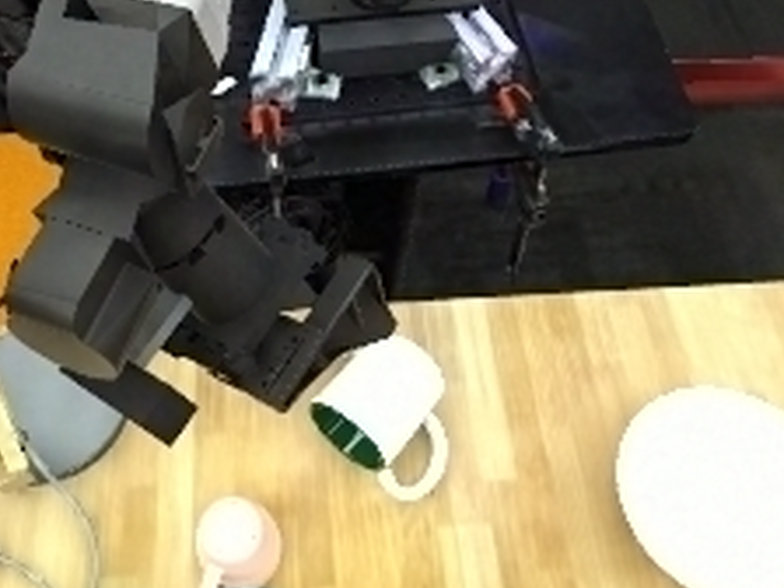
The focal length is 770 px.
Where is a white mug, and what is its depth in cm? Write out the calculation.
Pixel: (376, 400)
Opposite edges: (346, 367), (444, 465)
Size in the image = √((444 - 346)² + (465 - 367)²) = 139 px
Physical size ≈ 11.0 cm
Depth = focal length × physical size / size in the image = 770 × 11.0 / 139 = 60.9 cm
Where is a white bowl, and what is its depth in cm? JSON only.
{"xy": [694, 505], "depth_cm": 57.7}
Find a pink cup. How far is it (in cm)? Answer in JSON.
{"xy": [229, 530], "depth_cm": 52.0}
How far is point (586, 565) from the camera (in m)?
0.564
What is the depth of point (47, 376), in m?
0.639
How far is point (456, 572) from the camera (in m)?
0.564
